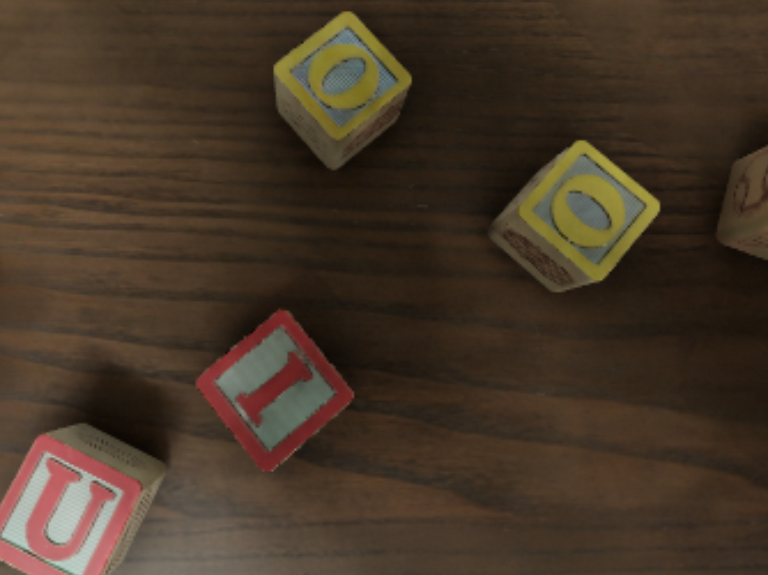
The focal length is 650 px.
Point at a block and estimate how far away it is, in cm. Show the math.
Location: (571, 212)
Endpoints: (529, 272), (619, 168)
Size in the image = √((619 − 529)² + (272 − 168)²) = 138 px
Physical size ≈ 4.1 cm
Depth = focal length × physical size / size in the image = 650 × 4.1 / 138 = 19.3 cm
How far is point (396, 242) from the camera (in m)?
0.206
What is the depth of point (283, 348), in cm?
16.9
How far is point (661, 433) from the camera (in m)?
0.195
